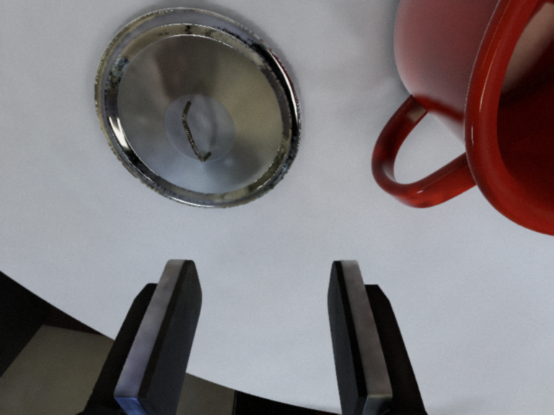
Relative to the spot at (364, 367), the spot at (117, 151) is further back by 0.096 meters.
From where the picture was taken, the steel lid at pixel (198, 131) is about 0.148 meters away.
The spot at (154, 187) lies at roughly 0.170 meters from the camera.
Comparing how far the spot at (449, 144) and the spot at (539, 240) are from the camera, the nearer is the spot at (449, 144).
